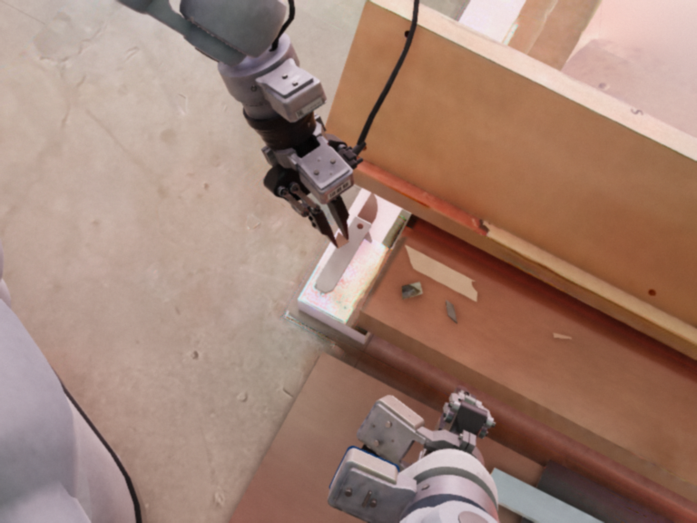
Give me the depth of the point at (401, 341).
1.212 m

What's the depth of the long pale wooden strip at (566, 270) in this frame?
1.167 m

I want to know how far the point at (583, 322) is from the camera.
1.191 m

